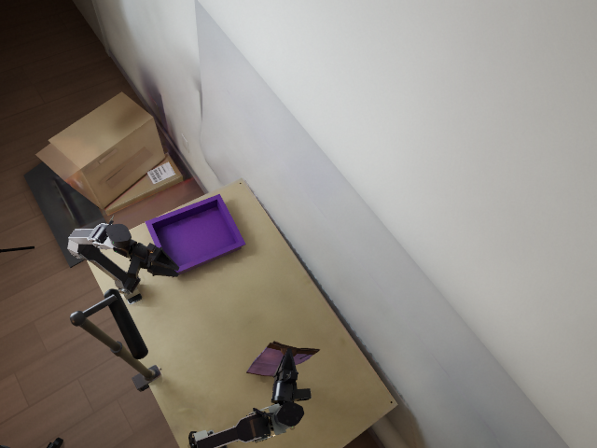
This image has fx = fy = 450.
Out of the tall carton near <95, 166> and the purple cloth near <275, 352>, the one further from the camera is the tall carton.
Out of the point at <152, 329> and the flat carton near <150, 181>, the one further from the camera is the flat carton near <150, 181>.
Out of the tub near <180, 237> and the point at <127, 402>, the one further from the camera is the point at <127, 402>.
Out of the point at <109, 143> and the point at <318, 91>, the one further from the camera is the point at <109, 143>.
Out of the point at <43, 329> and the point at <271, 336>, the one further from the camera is the point at <43, 329>.
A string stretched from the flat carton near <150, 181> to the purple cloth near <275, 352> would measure 1.9 m.
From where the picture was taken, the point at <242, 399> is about 1.7 m away.
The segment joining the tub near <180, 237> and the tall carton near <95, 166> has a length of 0.9 m.
